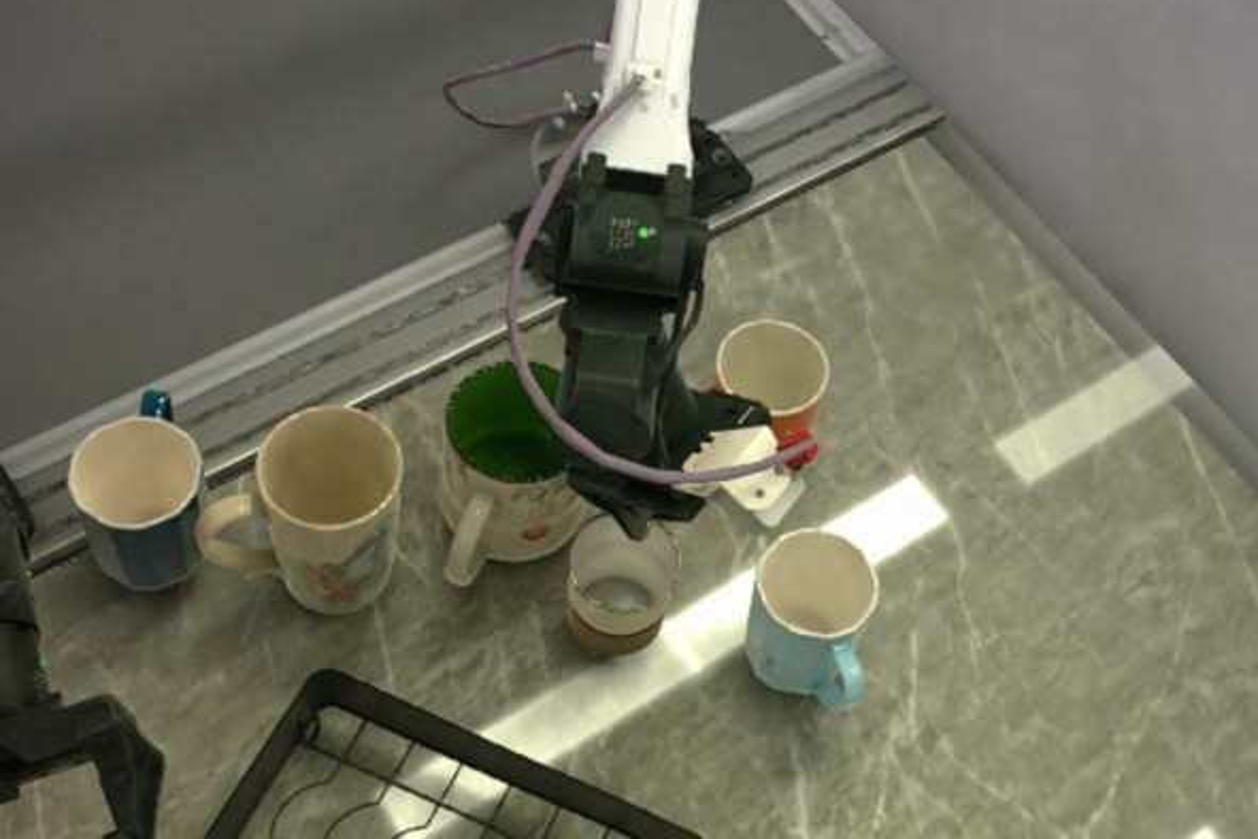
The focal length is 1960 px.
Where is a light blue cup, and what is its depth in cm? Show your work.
Pixel: (822, 620)
Edges: (749, 608), (867, 625)
Span in the image = √((867 − 749)² + (625 − 608)²) = 119 px
Physical span ≈ 8.2 cm
Depth = focal length × physical span ÷ span in the image = 1960 × 8.2 ÷ 119 = 135.1 cm
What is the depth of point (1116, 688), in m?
1.42
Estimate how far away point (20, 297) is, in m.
1.46
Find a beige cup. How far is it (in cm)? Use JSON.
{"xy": [313, 480], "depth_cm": 134.0}
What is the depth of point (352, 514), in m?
1.38
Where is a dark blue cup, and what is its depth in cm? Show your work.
Pixel: (128, 490)
Edges: (108, 426), (185, 578)
Span in the image = √((185 − 108)² + (578 − 426)²) = 170 px
Physical span ≈ 11.8 cm
Depth = focal length × physical span ÷ span in the image = 1960 × 11.8 ÷ 170 = 136.0 cm
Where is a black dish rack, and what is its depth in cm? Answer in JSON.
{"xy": [611, 810], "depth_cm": 125.1}
